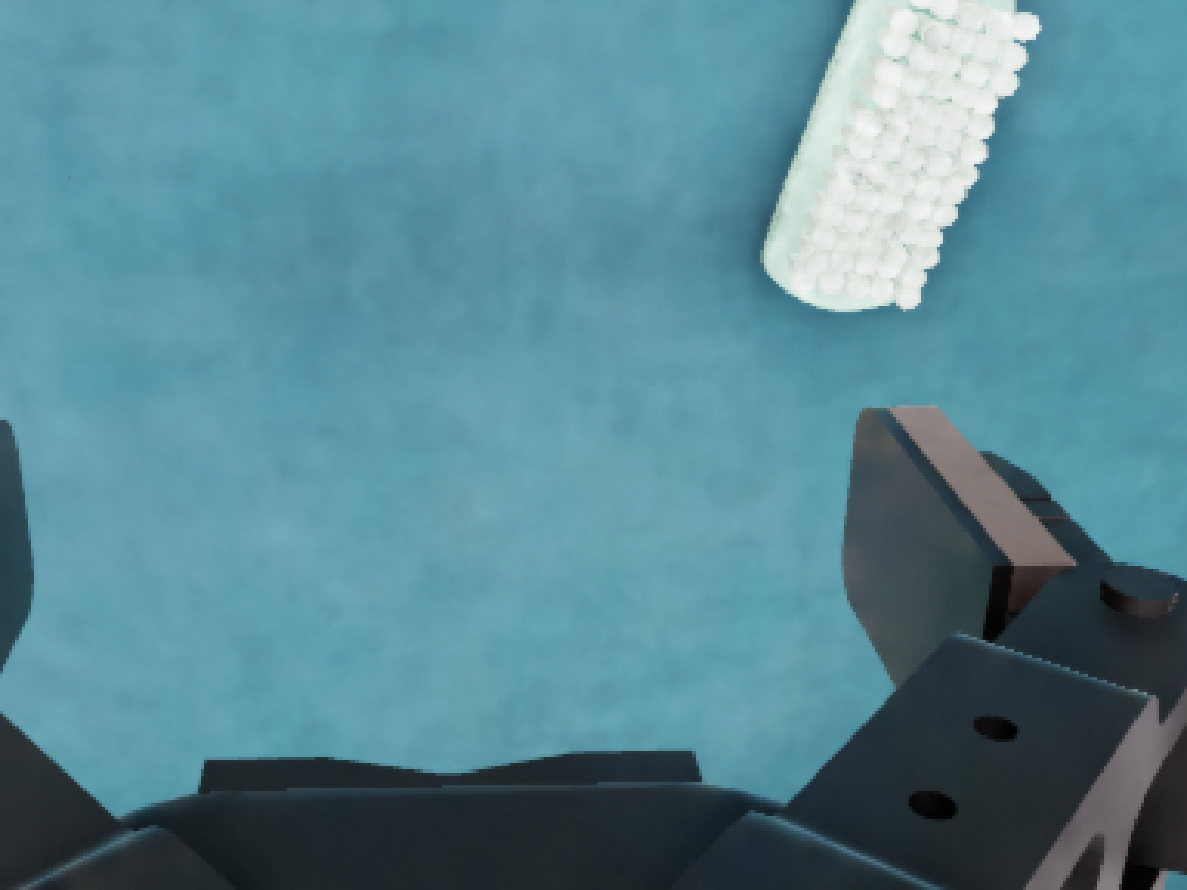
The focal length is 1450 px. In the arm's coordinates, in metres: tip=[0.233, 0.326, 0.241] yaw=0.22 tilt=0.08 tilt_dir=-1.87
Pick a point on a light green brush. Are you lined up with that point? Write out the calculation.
Light green brush: at (854, 220)
Spot straight below the gripper: (461, 87)
Offset right in the image ≈ 0.082 m
Offset up in the image ≈ -0.023 m
Image right, in the arm's axes = (cos(yaw), sin(yaw)) = (cos(0.22), sin(0.22)) = (0.976, 0.218)
Image up, in the arm's axes = (-sin(yaw), cos(yaw)) = (-0.218, 0.976)
Move = offset right × image right + offset up × image up = 0.082 × (0.976, 0.218) + (-0.023) × (-0.218, 0.976) = (0.085, -0.005) m
New position = tip + move = (0.233, 0.326) + (0.085, -0.005) = (0.318, 0.321) m
Distance to move = √(0.085² + (-0.005)²) = 0.085 m
Lined up (within 0.02 m)? 0.085 ≥ 0.02, so no
